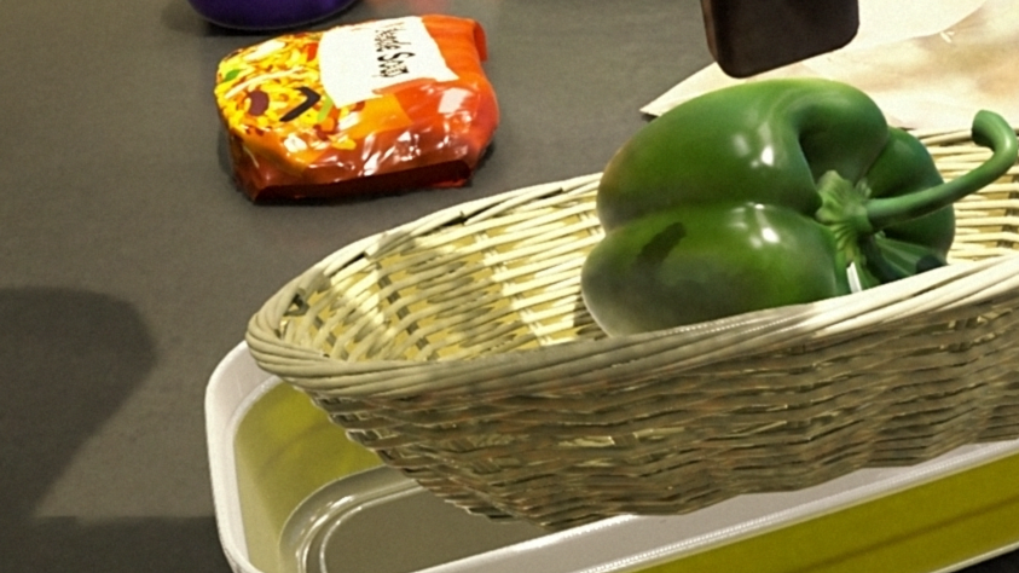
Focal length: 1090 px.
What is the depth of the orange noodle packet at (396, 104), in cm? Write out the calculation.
Real span ~ 13.3 cm
Endpoints: (218, 121), (495, 95)
Span in pixels = sqrt((495 - 218)**2 + (121 - 95)**2) = 278 px
Distance = focal length * real span / span in pixels = 1090 * 13.3 / 278 = 52.1 cm
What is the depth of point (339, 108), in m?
0.516
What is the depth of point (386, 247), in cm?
30.0
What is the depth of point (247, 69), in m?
0.559
